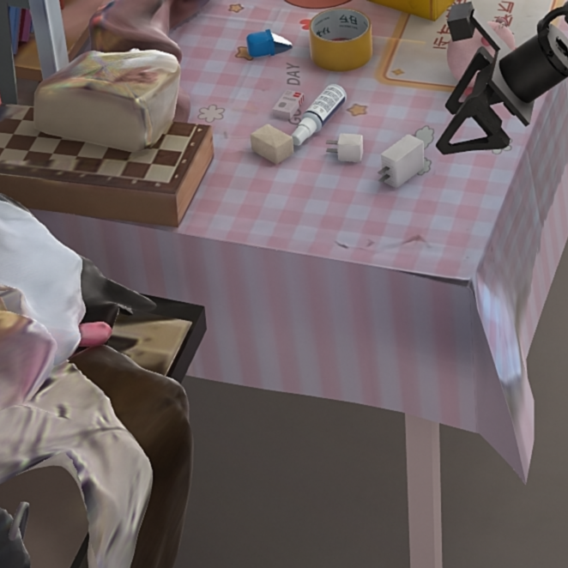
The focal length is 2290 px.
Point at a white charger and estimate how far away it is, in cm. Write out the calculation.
Pixel: (395, 162)
Edges: (381, 176), (423, 144)
Span in pixels = sqrt((423 - 381)^2 + (176 - 144)^2) = 53 px
Real span ≈ 6.5 cm
Depth = focal length * real span / span in pixels = 2290 * 6.5 / 53 = 280.8 cm
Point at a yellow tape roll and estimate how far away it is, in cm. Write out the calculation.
Pixel: (335, 60)
Edges: (309, 41), (371, 38)
Span in pixels = sqrt((371 - 309)^2 + (41 - 38)^2) = 62 px
Real span ≈ 8.1 cm
Depth = focal length * real span / span in pixels = 2290 * 8.1 / 62 = 299.2 cm
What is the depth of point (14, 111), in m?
2.915
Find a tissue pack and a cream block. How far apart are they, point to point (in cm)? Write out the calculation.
Tissue pack: pixel (138, 90), depth ≈ 279.4 cm
Cream block: pixel (272, 140), depth ≈ 288.1 cm
Offset in the image plane ≈ 16.9 cm
Depth offset = 288.1 - 279.4 = 8.7 cm
Total distance = sqrt(offset in the image plane^2 + depth offset^2) = sqrt(16.9^2 + 8.7^2) = 19.0 cm
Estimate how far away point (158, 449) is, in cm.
250.4
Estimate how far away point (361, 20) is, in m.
3.060
